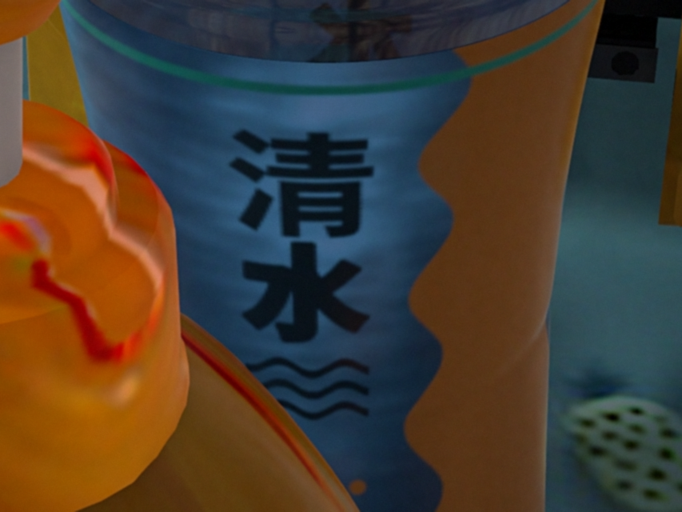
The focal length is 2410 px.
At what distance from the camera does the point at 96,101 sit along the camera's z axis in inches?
14.90

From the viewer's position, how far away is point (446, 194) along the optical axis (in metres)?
0.371

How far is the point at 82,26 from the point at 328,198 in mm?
46

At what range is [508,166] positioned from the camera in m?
0.376

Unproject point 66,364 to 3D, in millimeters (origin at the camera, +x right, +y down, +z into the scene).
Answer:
(-24, 10, 212)

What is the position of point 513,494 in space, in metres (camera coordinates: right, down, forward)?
(0.030, 0.042, 0.423)

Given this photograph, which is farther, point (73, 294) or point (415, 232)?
point (415, 232)

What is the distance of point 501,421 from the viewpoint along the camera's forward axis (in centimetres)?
41.2

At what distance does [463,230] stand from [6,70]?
0.589ft

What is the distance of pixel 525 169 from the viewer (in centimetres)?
38.0

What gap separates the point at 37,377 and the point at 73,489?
0.013 meters

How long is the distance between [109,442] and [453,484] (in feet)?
0.640

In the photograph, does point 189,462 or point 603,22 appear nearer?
point 189,462

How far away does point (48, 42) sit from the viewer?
450mm

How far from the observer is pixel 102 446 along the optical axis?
219 mm

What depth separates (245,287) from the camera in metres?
0.380

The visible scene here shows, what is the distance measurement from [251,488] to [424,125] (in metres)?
0.137

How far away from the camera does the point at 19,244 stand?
8.25 inches

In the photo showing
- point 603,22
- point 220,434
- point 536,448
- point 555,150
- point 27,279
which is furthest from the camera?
point 603,22

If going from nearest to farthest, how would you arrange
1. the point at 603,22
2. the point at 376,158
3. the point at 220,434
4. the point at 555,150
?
the point at 220,434 < the point at 376,158 < the point at 555,150 < the point at 603,22

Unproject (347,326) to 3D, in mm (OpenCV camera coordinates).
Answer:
(1, 11, 383)

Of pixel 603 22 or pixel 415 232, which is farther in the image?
pixel 603 22

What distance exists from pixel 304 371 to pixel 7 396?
7.07 inches
